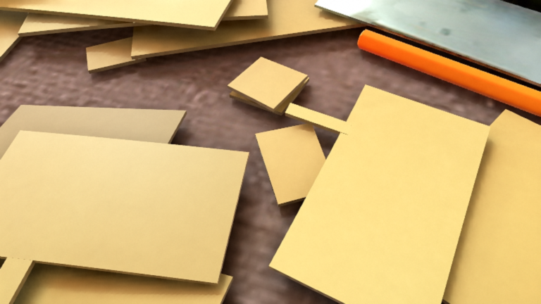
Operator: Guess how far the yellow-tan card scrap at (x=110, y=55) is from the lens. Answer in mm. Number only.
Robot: 150
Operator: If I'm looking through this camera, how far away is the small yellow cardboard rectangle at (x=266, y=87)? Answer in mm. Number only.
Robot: 134
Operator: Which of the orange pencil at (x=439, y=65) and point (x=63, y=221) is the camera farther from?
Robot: orange pencil at (x=439, y=65)
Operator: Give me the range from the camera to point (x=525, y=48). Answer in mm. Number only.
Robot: 139
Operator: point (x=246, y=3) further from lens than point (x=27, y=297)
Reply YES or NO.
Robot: YES
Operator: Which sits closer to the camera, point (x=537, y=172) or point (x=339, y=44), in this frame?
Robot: point (x=537, y=172)
